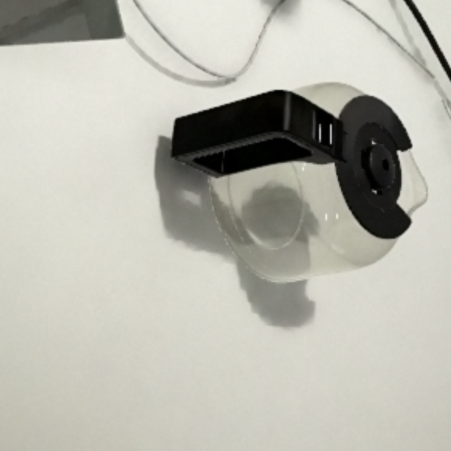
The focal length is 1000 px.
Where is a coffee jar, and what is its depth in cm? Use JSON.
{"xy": [332, 206], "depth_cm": 60.4}
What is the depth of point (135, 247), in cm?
58.5
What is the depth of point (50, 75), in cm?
56.1
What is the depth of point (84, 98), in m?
0.578
